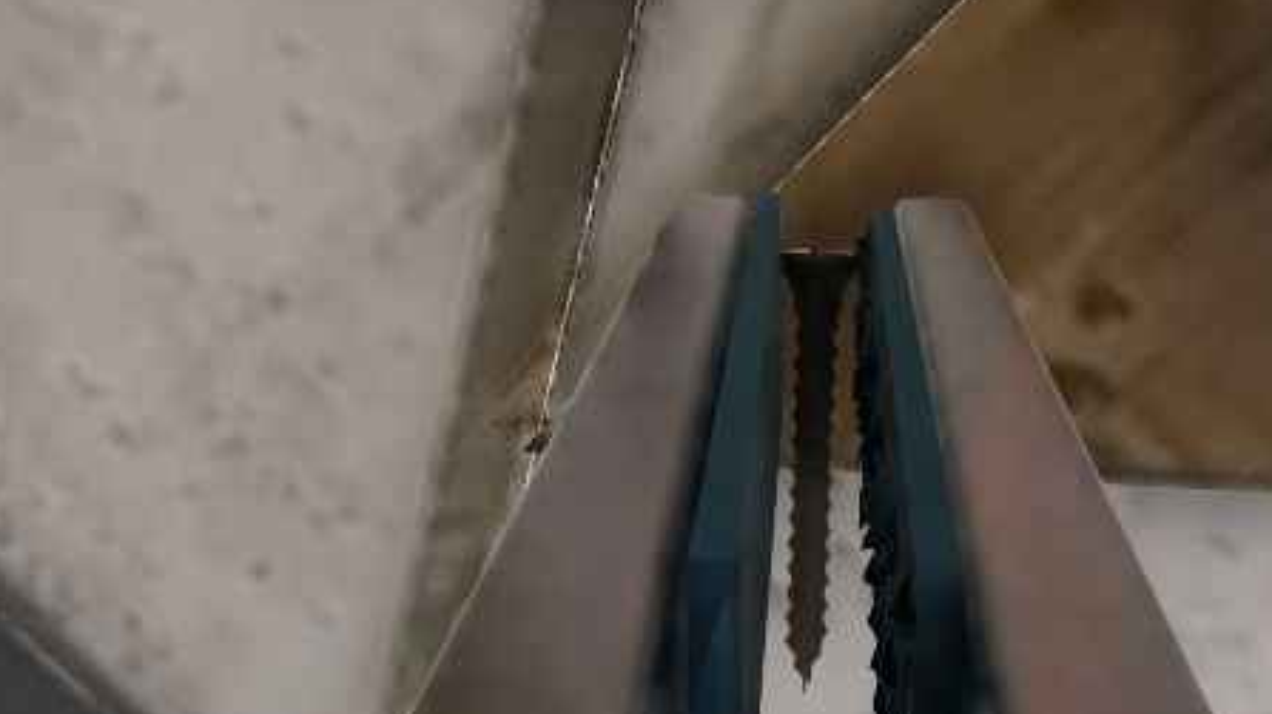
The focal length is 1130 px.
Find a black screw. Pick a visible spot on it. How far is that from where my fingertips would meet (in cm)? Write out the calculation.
Where the fingertips would meet: pixel (818, 307), depth ~ 9.7 cm
Black screw: pixel (815, 396), depth ~ 9.3 cm
Forward = object depth - fingertip depth = 9.3 - 9.7 = -0.4 cm
Right of the fingertips ~ 0.0 cm
Down from the fingertips ~ 0.8 cm
Distance = sqrt(forward**2 + right**2 + down**2) = sqrt((-0.4)**2 + 0.0**2 + 0.8**2) = 0.9 cm
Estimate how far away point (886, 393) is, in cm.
6.3
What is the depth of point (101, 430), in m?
0.155
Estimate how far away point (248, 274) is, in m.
0.148
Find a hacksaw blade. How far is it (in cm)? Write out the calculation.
Pixel: (590, 49)
Edges: (489, 211), (588, 234)
Span in the image = sqrt((588 - 489)**2 + (234 - 211)**2) = 102 px
Real span ~ 1.3 cm
Distance from the camera = focal length * real span / span in the image = 1130 * 1.3 / 102 = 14.4 cm
